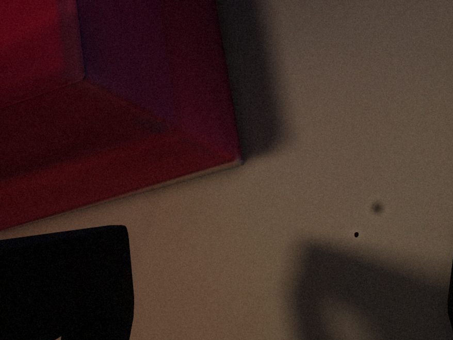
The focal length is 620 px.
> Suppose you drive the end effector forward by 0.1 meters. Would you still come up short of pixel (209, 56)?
nope
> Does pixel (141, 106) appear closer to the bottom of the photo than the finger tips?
nope
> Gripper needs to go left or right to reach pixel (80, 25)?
left
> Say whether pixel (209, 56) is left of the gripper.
yep
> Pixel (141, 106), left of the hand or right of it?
left
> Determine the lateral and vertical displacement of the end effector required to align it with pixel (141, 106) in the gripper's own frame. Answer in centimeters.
2.5 left; 1.9 up
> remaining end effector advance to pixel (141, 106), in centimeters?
2.1
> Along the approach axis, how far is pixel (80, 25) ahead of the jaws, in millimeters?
13
